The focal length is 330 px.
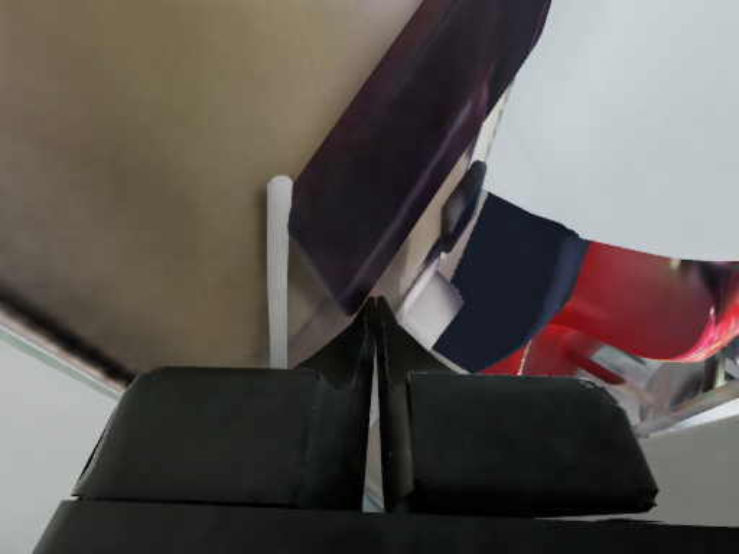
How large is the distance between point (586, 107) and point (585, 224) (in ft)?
0.23

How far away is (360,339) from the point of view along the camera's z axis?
3.69 inches

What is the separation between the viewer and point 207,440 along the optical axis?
0.03 metres

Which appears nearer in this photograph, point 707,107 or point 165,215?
point 165,215

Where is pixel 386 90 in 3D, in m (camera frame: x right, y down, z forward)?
(0.004, -0.041, 0.073)

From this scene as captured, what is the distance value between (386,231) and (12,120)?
0.296 feet

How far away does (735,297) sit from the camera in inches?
7.93

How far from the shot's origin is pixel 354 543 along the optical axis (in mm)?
24

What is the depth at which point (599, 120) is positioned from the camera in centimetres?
16.3

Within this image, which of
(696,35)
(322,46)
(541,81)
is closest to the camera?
(322,46)

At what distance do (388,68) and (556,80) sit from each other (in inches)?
5.14

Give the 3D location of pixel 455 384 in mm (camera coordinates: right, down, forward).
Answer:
(8, 10, 31)

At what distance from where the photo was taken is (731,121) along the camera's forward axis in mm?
138

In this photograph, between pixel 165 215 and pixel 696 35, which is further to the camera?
pixel 696 35

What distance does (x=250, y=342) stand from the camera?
0.09 m

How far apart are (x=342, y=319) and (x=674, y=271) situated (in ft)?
0.75

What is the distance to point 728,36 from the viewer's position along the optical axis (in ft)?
0.41
